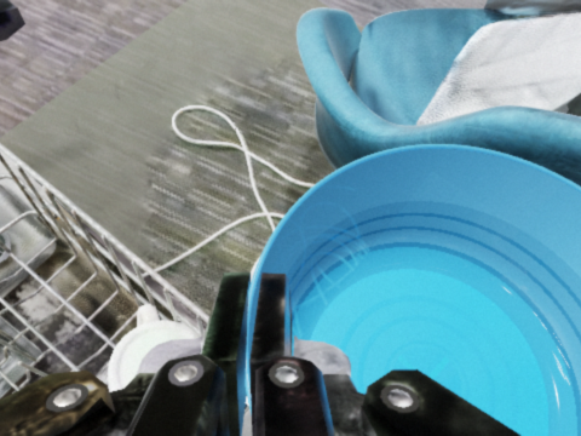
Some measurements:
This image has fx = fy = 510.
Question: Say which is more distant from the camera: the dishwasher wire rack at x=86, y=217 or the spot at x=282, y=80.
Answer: spot at x=282, y=80

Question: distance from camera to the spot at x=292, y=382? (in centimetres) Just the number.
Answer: 9

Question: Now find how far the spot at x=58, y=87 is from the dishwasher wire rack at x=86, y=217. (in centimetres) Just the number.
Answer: 116

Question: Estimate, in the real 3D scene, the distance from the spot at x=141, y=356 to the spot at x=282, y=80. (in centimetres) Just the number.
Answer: 117

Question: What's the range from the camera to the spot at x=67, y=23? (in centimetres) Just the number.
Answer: 148

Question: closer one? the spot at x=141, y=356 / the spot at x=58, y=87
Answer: spot at x=141, y=356

